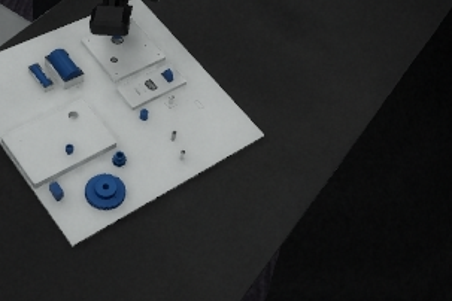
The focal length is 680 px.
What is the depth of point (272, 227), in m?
1.09
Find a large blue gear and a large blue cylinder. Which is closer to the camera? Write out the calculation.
Large blue gear: at (111, 197), depth ≈ 104.7 cm
Large blue cylinder: at (58, 55), depth ≈ 116.6 cm
Compare the depths: 104.7 < 116.6
Closer: large blue gear
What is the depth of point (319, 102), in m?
1.26
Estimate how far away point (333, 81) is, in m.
1.30
